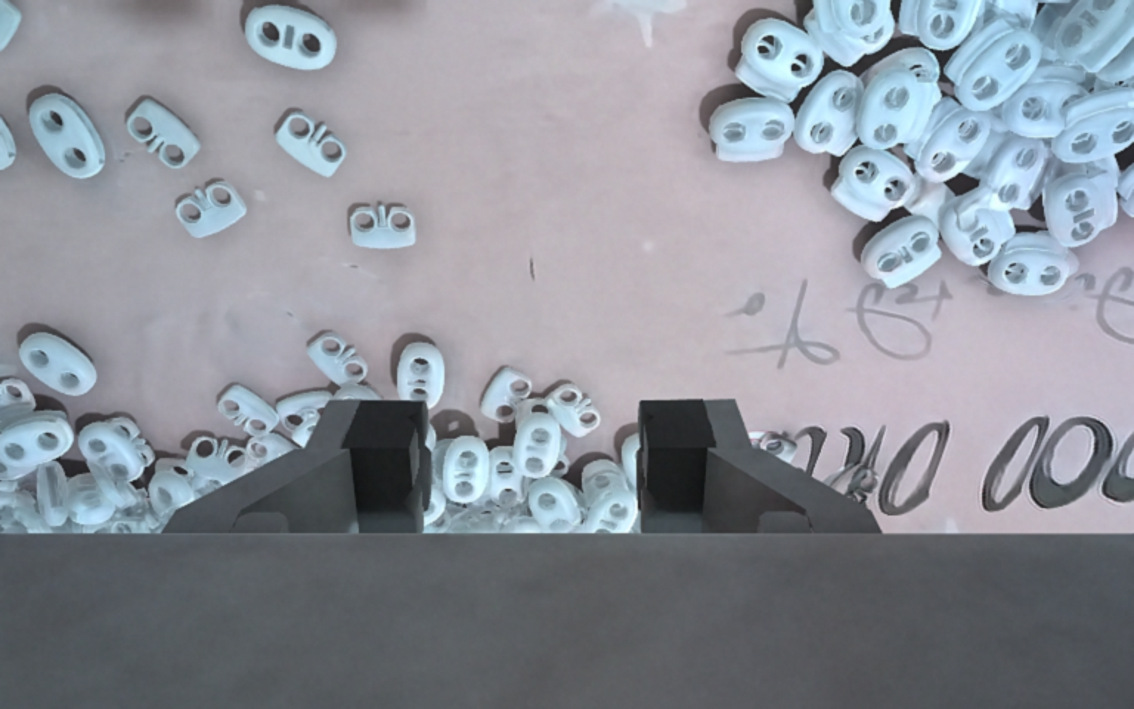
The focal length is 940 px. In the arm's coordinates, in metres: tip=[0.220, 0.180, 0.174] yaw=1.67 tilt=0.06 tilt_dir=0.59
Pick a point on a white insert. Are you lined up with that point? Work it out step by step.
White insert: pixel (387, 231)
Spot straight below the gripper: (534, 183)
Offset right in the image ~ -0.041 m
Offset up in the image ~ -0.012 m
Image right, in the arm's axes = (cos(yaw), sin(yaw)) = (cos(1.67), sin(1.67)) = (-0.099, 0.995)
Image up, in the arm's axes = (-sin(yaw), cos(yaw)) = (-0.995, -0.099)
Move = offset right * image right + offset up * image up = -0.041 * (-0.099, 0.995) + (-0.012) * (-0.995, -0.099) = (0.016, -0.040) m
Target = tip + move = (0.220, 0.180) + (0.016, -0.040) = (0.236, 0.140) m
Length of the move = sqrt(0.016**2 + (-0.040)**2) = 0.043 m
Lined up (within 0.02 m)? 0.043 >= 0.02, so no
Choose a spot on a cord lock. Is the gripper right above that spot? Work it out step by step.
Cord lock: pixel (919, 248)
Spot straight below the gripper: (534, 183)
Offset right in the image ~ 0.108 m
Offset up in the image ~ -0.018 m
Image right, in the arm's axes = (cos(yaw), sin(yaw)) = (cos(1.67), sin(1.67)) = (-0.099, 0.995)
Image up, in the arm's axes = (-sin(yaw), cos(yaw)) = (-0.995, -0.099)
Move = offset right * image right + offset up * image up = 0.108 * (-0.099, 0.995) + (-0.018) * (-0.995, -0.099) = (0.007, 0.109) m
Target = tip + move = (0.220, 0.180) + (0.007, 0.109) = (0.227, 0.289) m
Length of the move = sqrt(0.007**2 + 0.109**2) = 0.109 m
Lined up (within 0.02 m)? 0.109 >= 0.02, so no
